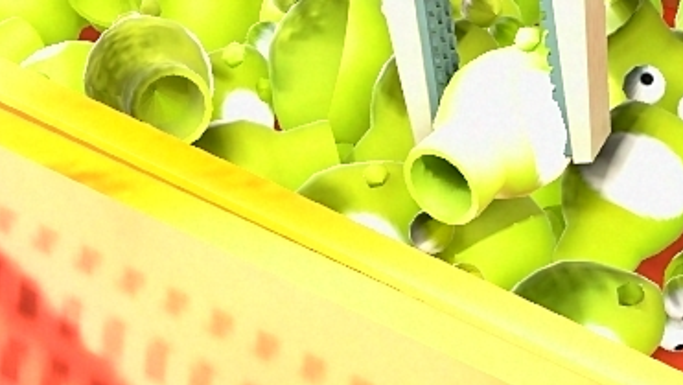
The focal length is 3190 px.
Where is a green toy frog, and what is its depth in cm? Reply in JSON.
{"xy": [512, 111], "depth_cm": 69.9}
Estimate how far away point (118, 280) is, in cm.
65.0
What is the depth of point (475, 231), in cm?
74.5
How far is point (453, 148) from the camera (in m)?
0.69
